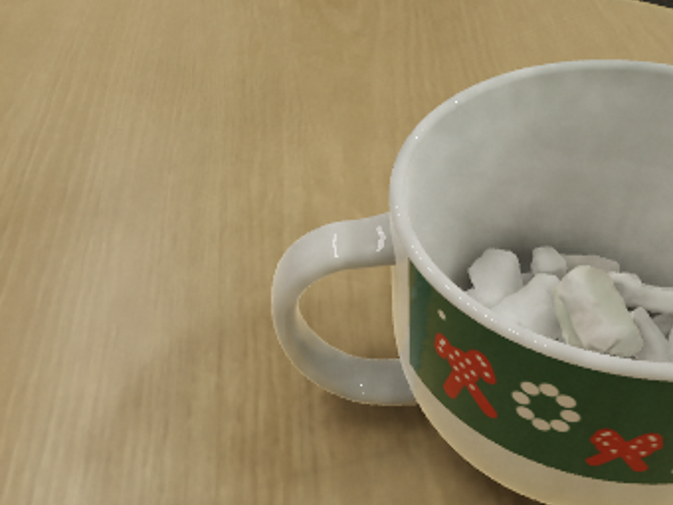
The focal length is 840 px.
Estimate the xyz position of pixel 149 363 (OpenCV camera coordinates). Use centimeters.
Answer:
(-6.8, 4.0, 30.1)

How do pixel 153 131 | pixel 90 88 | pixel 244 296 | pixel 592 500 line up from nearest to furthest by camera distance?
1. pixel 592 500
2. pixel 244 296
3. pixel 153 131
4. pixel 90 88

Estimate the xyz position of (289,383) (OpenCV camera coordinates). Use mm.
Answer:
(-16, 46, 293)

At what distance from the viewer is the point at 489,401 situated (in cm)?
21.2

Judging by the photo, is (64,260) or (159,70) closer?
(64,260)

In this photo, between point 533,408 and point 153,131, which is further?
point 153,131

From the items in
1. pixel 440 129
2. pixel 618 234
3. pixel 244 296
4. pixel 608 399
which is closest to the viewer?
pixel 608 399

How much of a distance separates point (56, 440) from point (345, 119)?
0.20m

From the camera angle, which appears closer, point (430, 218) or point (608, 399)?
point (608, 399)

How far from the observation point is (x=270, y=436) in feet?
0.91

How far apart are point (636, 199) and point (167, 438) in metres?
0.17

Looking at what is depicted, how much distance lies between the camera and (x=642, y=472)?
0.687 ft

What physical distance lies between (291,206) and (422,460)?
0.13m

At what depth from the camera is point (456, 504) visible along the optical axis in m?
0.26

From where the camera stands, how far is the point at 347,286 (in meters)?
0.33

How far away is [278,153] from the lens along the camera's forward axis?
15.17 inches

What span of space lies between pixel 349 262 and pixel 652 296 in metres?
0.11

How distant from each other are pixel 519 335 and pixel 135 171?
238 mm

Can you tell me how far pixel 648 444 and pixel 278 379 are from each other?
0.13m

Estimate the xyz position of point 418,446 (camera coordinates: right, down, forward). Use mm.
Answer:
(26, 62, 274)

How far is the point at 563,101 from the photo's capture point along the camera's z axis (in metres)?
0.27

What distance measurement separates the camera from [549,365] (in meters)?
0.19

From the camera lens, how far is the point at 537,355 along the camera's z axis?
0.623 feet
